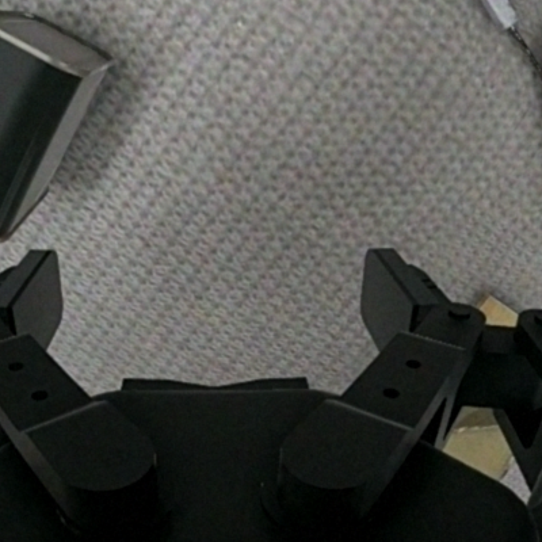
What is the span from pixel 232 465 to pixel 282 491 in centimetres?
1.1

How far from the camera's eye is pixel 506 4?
0.255m

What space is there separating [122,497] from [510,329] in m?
0.090

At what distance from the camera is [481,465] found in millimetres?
382

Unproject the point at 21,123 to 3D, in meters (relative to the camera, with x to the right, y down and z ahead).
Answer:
(-0.095, -0.054, 0.183)

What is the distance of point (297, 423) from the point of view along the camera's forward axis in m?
0.079

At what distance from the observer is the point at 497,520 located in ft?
0.197

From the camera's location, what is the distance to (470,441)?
1.200 feet

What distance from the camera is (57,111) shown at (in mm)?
189

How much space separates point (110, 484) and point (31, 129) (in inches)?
6.66

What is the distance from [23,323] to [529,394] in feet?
0.365

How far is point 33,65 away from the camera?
174mm

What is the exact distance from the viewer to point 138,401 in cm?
8.1

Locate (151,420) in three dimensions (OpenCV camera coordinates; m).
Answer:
(-0.017, 0.023, 0.077)

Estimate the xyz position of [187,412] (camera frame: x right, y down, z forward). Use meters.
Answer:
(-0.012, 0.022, 0.080)

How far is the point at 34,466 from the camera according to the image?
62 millimetres
